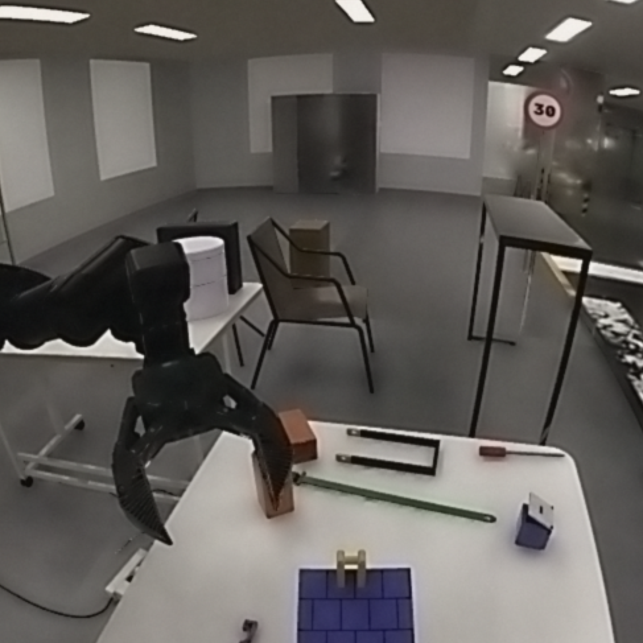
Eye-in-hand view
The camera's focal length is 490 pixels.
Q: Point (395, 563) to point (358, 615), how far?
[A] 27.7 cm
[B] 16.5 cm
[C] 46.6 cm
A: [A] 27.7 cm
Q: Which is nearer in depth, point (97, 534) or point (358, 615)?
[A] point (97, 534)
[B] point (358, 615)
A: [B] point (358, 615)
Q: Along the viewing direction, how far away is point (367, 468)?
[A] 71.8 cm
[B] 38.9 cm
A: [A] 71.8 cm
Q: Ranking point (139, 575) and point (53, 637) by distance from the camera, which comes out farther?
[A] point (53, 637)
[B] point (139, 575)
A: [A] point (53, 637)
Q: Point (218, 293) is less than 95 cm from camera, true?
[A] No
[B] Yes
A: [A] No
